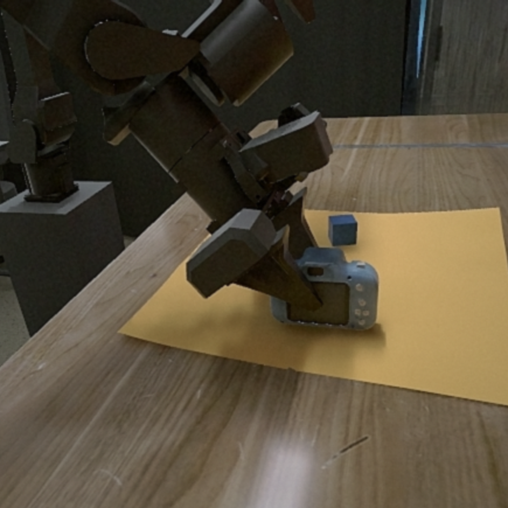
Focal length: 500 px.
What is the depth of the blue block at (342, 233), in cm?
53.3
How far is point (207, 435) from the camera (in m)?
0.320
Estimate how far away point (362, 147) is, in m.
0.838
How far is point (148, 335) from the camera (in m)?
0.416
